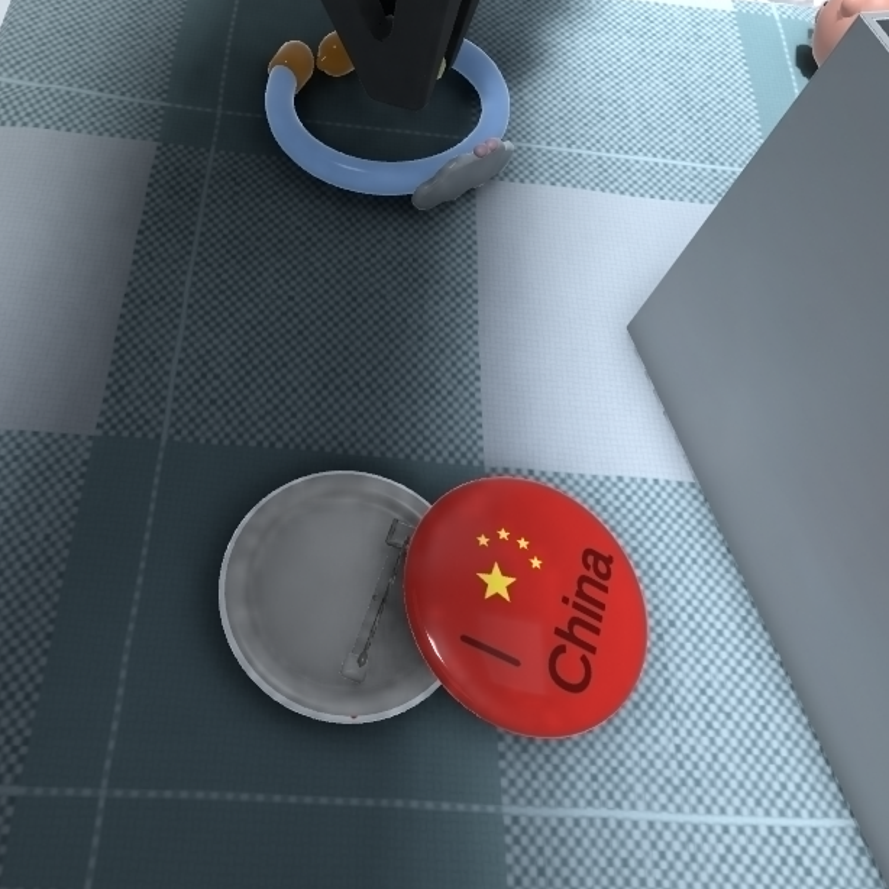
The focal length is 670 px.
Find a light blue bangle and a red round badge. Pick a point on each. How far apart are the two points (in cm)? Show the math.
Light blue bangle: at (293, 61), depth ≈ 15.8 cm
Red round badge: at (555, 620), depth ≈ 10.9 cm
Offset in the image plane ≈ 13.1 cm
Depth offset = 15.8 - 10.9 = 4.9 cm
Total distance = sqrt(offset in the image plane^2 + depth offset^2) = sqrt(13.1^2 + 4.9^2) = 14.0 cm
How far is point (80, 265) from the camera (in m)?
0.14
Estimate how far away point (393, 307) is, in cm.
14.3
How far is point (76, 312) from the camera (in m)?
0.14
